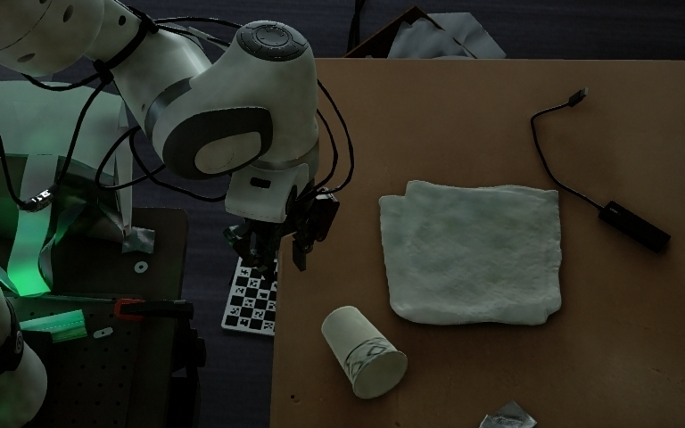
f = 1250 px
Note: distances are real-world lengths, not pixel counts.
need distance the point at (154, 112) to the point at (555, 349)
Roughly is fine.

About 2 feet, straight-line.

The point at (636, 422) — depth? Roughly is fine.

Approximately 5 feet.

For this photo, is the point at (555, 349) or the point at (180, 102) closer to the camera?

Pretty sure it's the point at (180, 102).

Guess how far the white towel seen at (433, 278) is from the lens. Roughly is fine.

The camera is 5 feet from the white towel seen at (433, 278).

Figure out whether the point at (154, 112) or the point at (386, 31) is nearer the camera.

The point at (154, 112), it seems.

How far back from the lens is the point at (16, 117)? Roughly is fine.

Close to 6 feet.

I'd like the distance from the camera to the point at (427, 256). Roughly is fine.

That's 5 feet.

